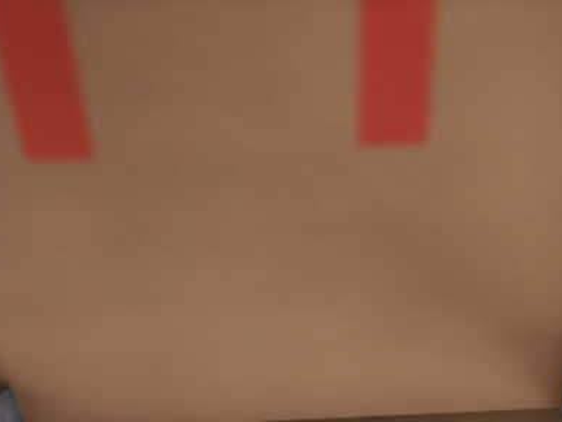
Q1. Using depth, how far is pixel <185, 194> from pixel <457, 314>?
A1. 0.042 meters

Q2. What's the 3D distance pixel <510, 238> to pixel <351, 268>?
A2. 0.021 meters

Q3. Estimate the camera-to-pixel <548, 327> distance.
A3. 0.110 meters

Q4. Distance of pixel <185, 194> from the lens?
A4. 0.097 meters

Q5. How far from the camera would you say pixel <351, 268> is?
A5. 0.104 meters

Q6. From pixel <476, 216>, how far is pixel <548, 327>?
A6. 0.023 meters

